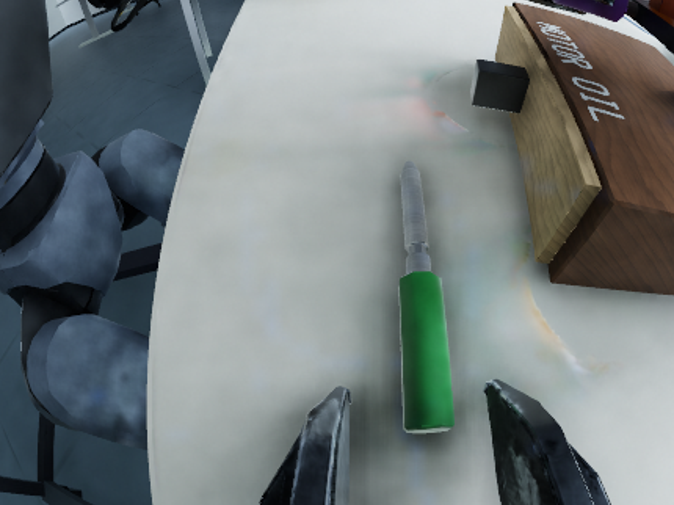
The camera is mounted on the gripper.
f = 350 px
> Gripper tips nearest to the green grey rod at column 419, row 326 or the surface at column 278, row 226?
the green grey rod at column 419, row 326
> Estimate the sideways and vertical offset of the dark brown block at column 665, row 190 from the gripper's line of sight. Round it.
right: 0.08 m; up: 0.06 m
> Is the gripper going to be short of the surface at column 422, row 88 even after moving 0.055 m in the direction it points? Return a boolean.
true
> My hand camera: how far up or down to the surface at column 514, row 143 from my aim? Round it.
up: 0.06 m
> What translation, sideways and vertical only, points the jaws at the surface at column 422, row 88? Round it.
right: 0.01 m; up: 0.08 m
> How far does the hand need to go straight ahead to be even with the surface at column 514, row 143? Round it.
approximately 0.10 m
> Camera distance of the dark brown block? Round it.
approximately 0.08 m
